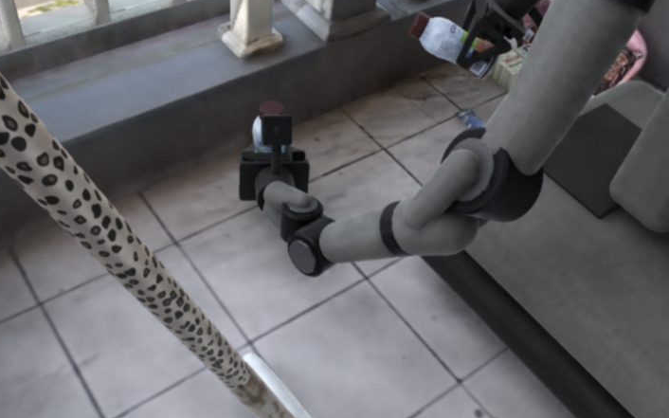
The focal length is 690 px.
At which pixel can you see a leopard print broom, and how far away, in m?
(61, 180), 0.274 m

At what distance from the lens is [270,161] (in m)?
1.009

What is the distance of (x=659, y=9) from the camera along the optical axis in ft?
4.528

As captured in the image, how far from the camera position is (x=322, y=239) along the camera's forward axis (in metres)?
0.860

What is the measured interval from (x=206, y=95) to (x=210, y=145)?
109 mm

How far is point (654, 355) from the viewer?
0.759m

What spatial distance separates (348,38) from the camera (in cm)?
115.9

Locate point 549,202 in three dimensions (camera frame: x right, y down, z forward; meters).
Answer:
(0.277, -0.009, 0.896)

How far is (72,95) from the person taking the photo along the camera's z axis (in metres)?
0.982

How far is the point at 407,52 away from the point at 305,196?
500mm

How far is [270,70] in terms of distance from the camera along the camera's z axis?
1.088 m

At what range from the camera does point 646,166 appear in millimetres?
818

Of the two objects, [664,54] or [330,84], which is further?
[664,54]

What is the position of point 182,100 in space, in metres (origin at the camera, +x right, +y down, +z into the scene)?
(-0.221, -0.157, 1.010)

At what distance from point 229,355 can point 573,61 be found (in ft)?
1.287

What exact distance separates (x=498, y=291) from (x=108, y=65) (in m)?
0.650

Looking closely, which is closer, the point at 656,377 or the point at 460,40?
the point at 656,377
